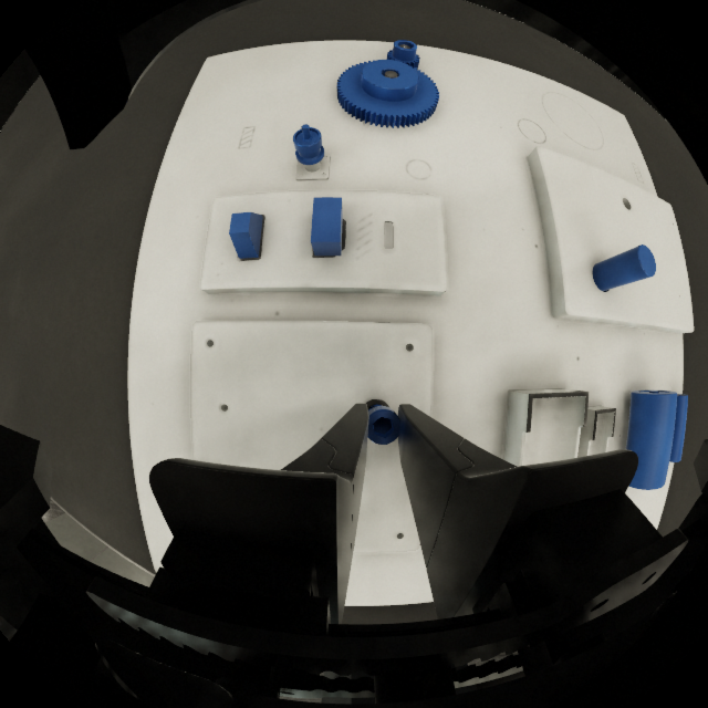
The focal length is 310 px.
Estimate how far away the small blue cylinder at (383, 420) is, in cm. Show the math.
Actual size: about 1.4 cm
Endpoints: (383, 444), (384, 406)
Size in the image = sqrt((384 - 383)^2 + (444 - 406)^2) = 38 px
Depth = focal length * actual size / size in the image = 310 * 1.4 / 38 = 11.4 cm
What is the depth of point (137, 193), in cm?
15.0
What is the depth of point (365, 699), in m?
0.157
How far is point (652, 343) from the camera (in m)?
0.143
